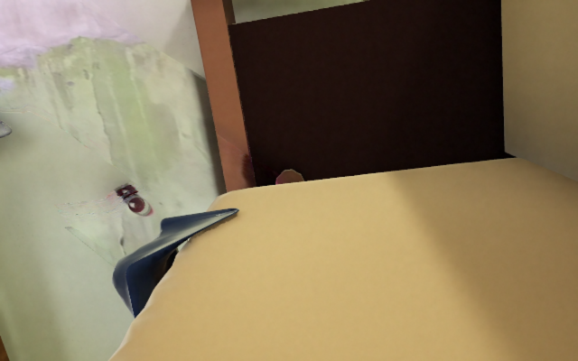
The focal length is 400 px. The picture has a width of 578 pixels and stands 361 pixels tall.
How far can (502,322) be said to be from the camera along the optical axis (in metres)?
0.231

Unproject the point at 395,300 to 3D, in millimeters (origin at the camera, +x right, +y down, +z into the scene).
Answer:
(71, 80, 269)

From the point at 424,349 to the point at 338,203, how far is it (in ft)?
0.882

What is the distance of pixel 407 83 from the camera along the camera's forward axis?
0.652 m

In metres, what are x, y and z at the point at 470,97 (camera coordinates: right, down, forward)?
(0.293, -0.133, 0.649)

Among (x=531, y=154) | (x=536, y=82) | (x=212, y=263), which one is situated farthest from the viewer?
(x=531, y=154)

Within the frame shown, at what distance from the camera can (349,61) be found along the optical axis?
25.61 inches

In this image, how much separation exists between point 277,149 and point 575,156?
1.386 ft

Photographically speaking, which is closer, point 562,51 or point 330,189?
point 562,51

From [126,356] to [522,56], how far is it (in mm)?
556

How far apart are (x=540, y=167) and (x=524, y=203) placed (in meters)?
0.140

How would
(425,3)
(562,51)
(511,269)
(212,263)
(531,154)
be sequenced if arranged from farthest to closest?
(425,3) → (531,154) → (562,51) → (212,263) → (511,269)

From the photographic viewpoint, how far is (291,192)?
21.80 inches

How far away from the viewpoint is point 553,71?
45.5 centimetres

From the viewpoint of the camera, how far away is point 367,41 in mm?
640

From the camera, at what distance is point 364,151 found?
2.249ft

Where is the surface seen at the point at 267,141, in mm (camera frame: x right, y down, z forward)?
(-37, -68, 695)

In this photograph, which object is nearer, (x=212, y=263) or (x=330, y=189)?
(x=212, y=263)

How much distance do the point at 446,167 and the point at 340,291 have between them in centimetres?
35.0

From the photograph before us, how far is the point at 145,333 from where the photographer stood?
0.900ft

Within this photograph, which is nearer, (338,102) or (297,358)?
(297,358)

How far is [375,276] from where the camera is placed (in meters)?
0.302

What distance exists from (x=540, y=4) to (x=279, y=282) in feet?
1.435
